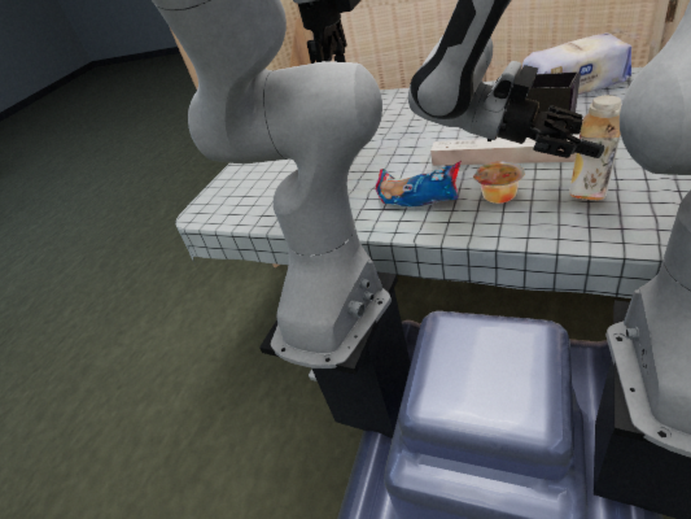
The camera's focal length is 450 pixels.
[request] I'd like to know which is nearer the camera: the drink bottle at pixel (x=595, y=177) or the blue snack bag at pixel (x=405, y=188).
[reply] the drink bottle
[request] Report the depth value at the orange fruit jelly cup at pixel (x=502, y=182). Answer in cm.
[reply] ~86.3 cm
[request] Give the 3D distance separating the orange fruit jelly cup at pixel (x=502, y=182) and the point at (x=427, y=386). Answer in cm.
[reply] ~44.9 cm
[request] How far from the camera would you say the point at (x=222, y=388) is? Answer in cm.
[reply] ~162.3 cm
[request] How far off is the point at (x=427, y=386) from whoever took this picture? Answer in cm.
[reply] ~60.0 cm
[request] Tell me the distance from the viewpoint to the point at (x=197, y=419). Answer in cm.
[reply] ~154.6 cm
